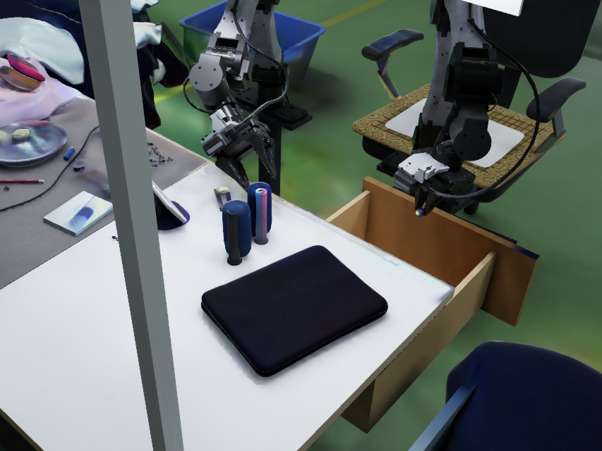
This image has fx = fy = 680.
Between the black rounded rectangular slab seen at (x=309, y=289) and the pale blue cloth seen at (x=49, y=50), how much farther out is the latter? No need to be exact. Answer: ~59 cm
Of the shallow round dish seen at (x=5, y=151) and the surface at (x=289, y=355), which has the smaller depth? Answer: the surface at (x=289, y=355)
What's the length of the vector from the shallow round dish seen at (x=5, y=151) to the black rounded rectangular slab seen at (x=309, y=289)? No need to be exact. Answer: ~72 cm
